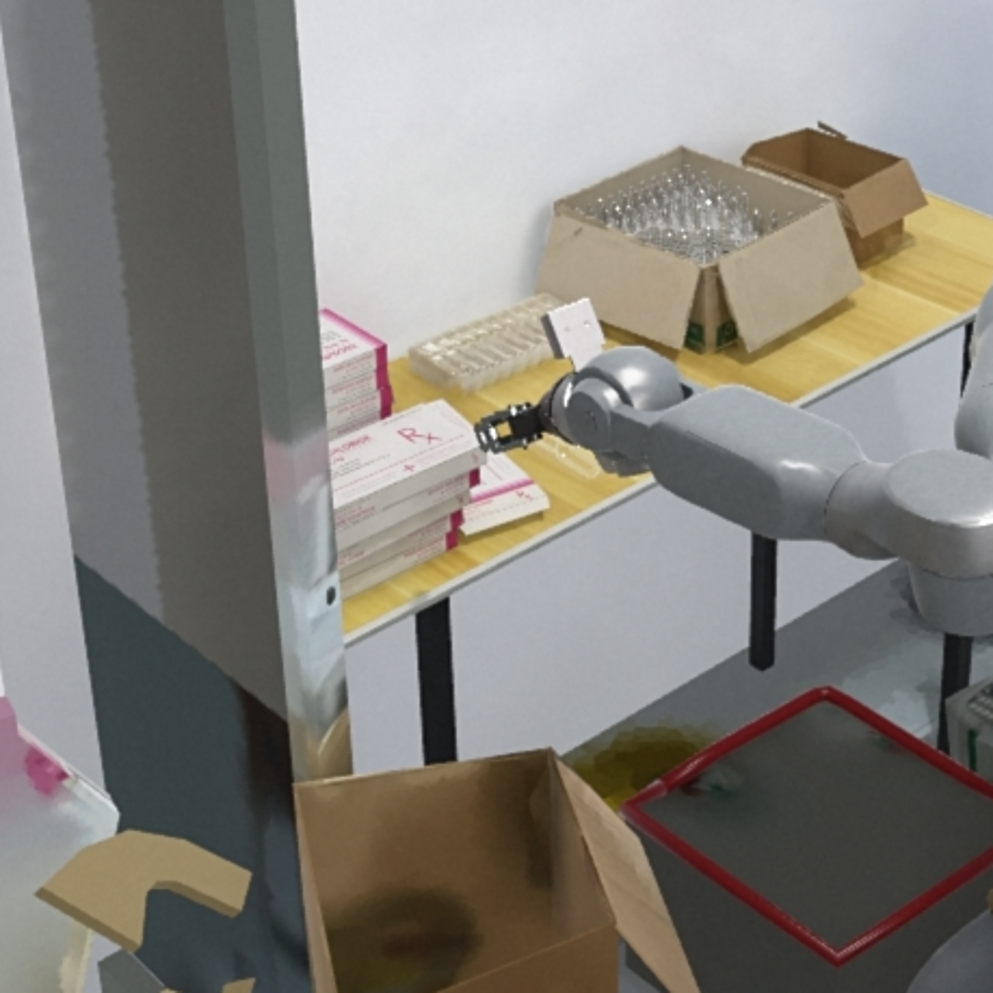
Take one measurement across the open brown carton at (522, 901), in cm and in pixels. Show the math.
True span: about 32.0 cm
Endpoints: (305, 922), (659, 889)
Apparent span = sqrt((659 - 305)^2 + (922 - 889)^2) = 356 px
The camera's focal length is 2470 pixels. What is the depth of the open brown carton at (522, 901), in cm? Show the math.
Distance from the camera = focal length * true span / apparent span = 2470 * 32.0 / 356 = 222.0 cm
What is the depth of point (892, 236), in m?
3.06
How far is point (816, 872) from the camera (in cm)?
280.3
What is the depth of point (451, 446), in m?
2.46
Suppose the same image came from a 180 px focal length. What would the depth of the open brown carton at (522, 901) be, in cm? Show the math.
Distance from the camera = focal length * true span / apparent span = 180 * 32.0 / 356 = 16.2 cm
